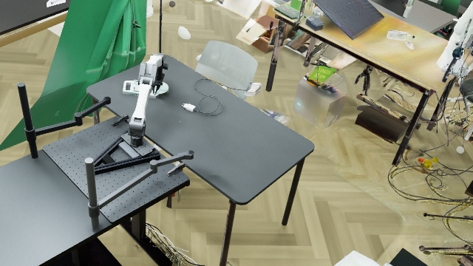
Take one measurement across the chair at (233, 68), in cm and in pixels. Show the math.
Real size ≈ 52.5 cm
Endpoints: (203, 50), (262, 86)
Size in pixels = √((262 - 203)² + (86 - 50)²) = 69 px
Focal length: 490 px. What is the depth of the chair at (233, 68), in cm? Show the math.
Distance = focal length × real size / size in pixels = 490 × 52.5 / 69 = 372.8 cm
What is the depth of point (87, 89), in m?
3.060
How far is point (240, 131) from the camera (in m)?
2.920
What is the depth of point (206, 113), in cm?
299.6
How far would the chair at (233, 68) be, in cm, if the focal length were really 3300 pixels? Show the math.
Distance = focal length × real size / size in pixels = 3300 × 52.5 / 69 = 2510.9 cm
